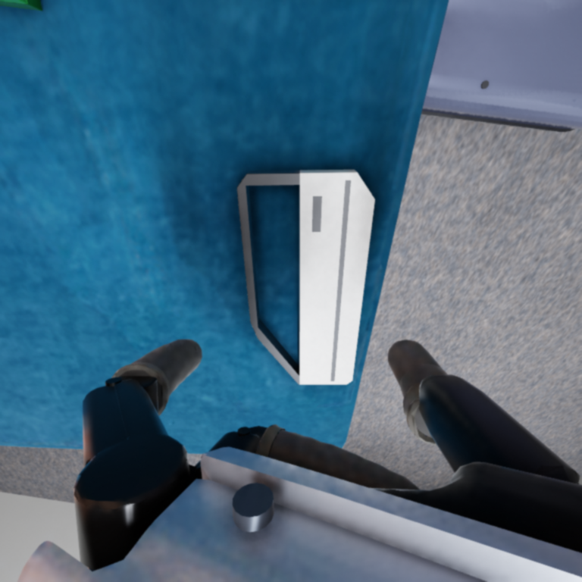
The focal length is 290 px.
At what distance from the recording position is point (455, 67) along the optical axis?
1.602 feet

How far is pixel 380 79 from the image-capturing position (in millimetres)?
142

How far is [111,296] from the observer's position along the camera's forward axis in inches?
8.11

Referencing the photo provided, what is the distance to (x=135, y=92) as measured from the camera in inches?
5.77

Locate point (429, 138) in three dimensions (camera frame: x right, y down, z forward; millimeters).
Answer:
(372, -411, 790)

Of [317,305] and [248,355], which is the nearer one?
[317,305]

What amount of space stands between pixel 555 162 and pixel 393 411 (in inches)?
42.47

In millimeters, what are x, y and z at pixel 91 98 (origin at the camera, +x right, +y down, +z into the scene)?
(-101, -97, 148)

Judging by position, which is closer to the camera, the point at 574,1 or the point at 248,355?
the point at 248,355

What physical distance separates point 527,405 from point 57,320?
170.1cm

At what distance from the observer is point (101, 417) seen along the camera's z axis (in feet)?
0.24

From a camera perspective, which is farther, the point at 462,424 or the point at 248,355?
the point at 248,355

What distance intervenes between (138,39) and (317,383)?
230 millimetres

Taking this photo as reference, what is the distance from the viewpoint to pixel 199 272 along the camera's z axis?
7.70 inches

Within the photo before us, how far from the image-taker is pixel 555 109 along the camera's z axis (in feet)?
1.72

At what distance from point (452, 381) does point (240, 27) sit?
172 millimetres

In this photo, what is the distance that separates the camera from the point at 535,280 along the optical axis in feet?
3.27
